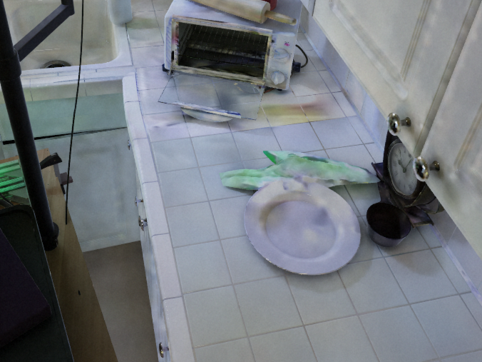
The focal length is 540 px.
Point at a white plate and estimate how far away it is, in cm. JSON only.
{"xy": [297, 234], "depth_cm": 120.3}
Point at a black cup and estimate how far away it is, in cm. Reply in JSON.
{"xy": [391, 217], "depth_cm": 123.3}
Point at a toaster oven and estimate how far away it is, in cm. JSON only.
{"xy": [216, 48], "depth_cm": 164.2}
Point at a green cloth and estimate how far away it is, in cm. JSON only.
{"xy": [297, 168], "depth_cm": 131.8}
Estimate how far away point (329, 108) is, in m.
1.553
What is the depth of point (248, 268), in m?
1.136
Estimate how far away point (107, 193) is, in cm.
193.9
